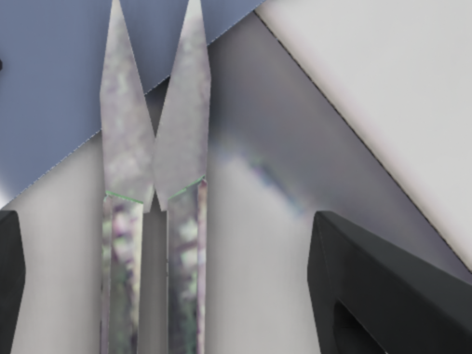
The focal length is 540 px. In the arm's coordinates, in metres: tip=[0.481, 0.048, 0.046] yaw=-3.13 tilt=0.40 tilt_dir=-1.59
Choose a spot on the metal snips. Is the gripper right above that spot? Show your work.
Metal snips: at (182, 124)
Spot straight below the gripper: (166, 222)
Error right in the image: about 0.003 m
Error up in the image: about 0.020 m
Image right, in the arm's axes = (cos(yaw), sin(yaw)) = (cos(-3.13), sin(-3.13)) = (-1.000, -0.012)
Image up, in the arm's axes = (-sin(yaw), cos(yaw)) = (0.012, -1.000)
Move = error right * image right + error up * image up = 0.003 * (-1.000, -0.012) + 0.020 * (0.012, -1.000) = (-0.003, -0.020) m
New position = tip + move = (0.481, 0.048) + (-0.003, -0.020) = (0.478, 0.028) m
Length of the move = sqrt((-0.003)^2 + (-0.020)^2) = 0.02022 m
Lined up (within 0.02 m)? 0.02022 >= 0.02, so no
